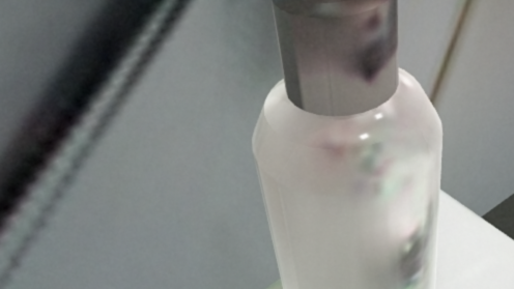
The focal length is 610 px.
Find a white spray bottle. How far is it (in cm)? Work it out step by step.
Location: (360, 286)
Edges: (269, 226), (439, 210)
Span in the image = √((439 - 269)² + (226 - 210)²) = 171 px
Physical span ≈ 3.8 cm
Distance = focal length × physical span / span in the image = 610 × 3.8 / 171 = 13.6 cm
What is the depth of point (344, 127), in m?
0.116
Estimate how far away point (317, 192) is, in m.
0.118
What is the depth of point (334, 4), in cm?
10.4
